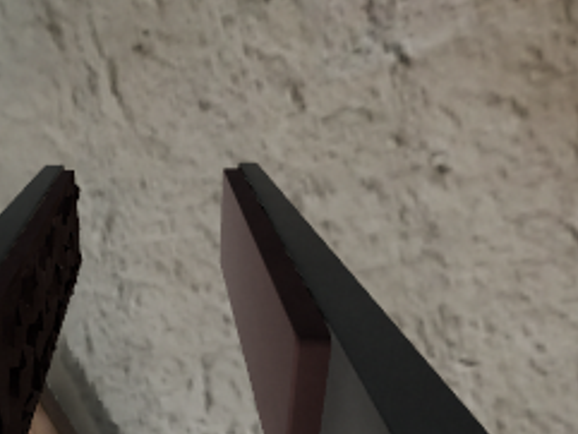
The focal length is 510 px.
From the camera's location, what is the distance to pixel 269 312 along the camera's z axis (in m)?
0.055

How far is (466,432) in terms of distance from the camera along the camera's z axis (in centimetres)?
3.6

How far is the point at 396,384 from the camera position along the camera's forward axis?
40mm

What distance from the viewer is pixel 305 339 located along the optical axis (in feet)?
0.150

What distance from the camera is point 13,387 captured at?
0.046 metres

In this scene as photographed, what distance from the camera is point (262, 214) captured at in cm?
7.2

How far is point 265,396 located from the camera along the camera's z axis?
5.8cm

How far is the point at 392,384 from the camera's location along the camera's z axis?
0.131 ft

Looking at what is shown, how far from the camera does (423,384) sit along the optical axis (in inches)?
1.59
